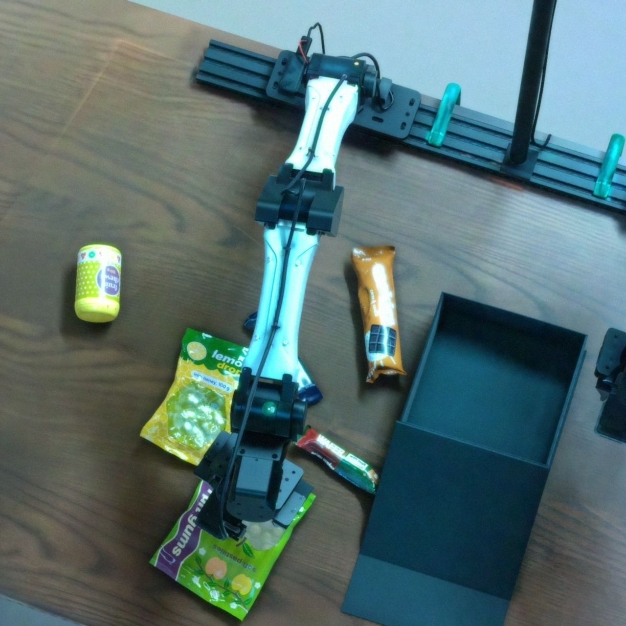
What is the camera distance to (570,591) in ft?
9.68

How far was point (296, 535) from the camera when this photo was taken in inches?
117.52

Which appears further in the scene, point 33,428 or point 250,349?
point 33,428

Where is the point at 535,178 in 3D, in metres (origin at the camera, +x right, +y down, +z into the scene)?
(0.294, -0.178, 3.085)

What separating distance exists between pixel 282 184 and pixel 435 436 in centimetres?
39.6

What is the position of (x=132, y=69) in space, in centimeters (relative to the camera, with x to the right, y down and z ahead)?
(-24.5, -33.1, 316.4)

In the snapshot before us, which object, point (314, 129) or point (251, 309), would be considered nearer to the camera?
point (314, 129)

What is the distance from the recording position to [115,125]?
3.14 m

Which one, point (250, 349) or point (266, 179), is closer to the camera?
point (250, 349)

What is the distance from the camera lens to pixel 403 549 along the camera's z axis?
2.96 metres

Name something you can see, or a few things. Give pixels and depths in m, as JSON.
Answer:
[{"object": "orange cookie pack", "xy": [387, 341], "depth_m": 3.007}, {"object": "black box", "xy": [444, 458], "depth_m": 2.932}]

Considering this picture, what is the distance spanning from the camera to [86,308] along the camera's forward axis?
3.02 m

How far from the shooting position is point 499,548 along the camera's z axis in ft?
9.64

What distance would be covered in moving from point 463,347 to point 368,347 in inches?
5.01

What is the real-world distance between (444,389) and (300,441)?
201 mm

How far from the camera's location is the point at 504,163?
10.094 ft

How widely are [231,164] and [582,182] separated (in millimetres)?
468

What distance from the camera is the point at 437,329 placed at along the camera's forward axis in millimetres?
3045
